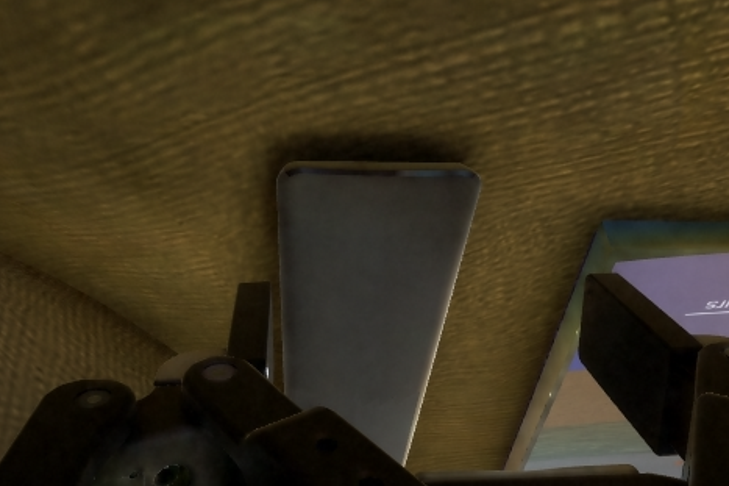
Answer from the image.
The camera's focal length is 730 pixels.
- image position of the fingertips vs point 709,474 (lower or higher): higher
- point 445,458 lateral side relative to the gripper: right
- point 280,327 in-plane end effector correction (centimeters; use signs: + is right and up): (-3.4, -2.9)
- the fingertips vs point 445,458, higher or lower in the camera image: higher
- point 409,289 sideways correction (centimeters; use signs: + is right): -0.1
